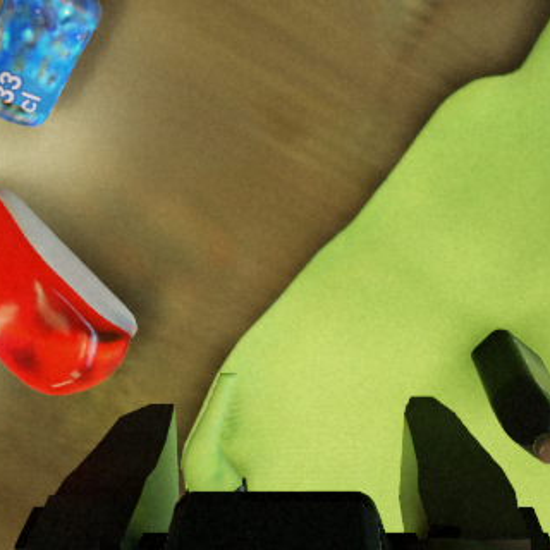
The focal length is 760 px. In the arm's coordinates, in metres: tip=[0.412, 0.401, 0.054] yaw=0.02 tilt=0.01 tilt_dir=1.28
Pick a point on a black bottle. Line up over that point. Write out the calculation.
Black bottle: pixel (537, 406)
Spot straight below the gripper: (292, 318)
Gap right in the image: about 0.065 m
Gap up in the image: about -0.006 m
Image right, in the arm's axes = (cos(yaw), sin(yaw)) = (cos(0.02), sin(0.02)) = (1.000, 0.020)
Image up, in the arm's axes = (-sin(yaw), cos(yaw)) = (-0.020, 1.000)
Move = gap right * image right + gap up * image up = 0.065 * (1.000, 0.020) + (-0.006) * (-0.020, 1.000) = (0.065, -0.005) m
New position = tip + move = (0.412, 0.401) + (0.065, -0.005) = (0.477, 0.396) m
Length of the move = sqrt(0.065^2 + (-0.005)^2) = 0.065 m
Lined up before moving (within 0.02 m)? 0.065 >= 0.02, so no
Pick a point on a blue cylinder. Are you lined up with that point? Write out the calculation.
Blue cylinder: pixel (9, 91)
Spot straight below the gripper: (292, 318)
Gap right in the image: about -0.070 m
Gap up in the image: about 0.072 m
Image right, in the arm's axes = (cos(yaw), sin(yaw)) = (cos(0.02), sin(0.02)) = (1.000, 0.020)
Image up, in the arm's axes = (-sin(yaw), cos(yaw)) = (-0.020, 1.000)
Move = gap right * image right + gap up * image up = -0.070 * (1.000, 0.020) + 0.072 * (-0.020, 1.000) = (-0.071, 0.071) m
New position = tip + move = (0.412, 0.401) + (-0.071, 0.071) = (0.341, 0.472) m
Length of the move = sqrt((-0.071)^2 + 0.071^2) = 0.100 m
Lined up (within 0.02 m)? 0.100 >= 0.02, so no
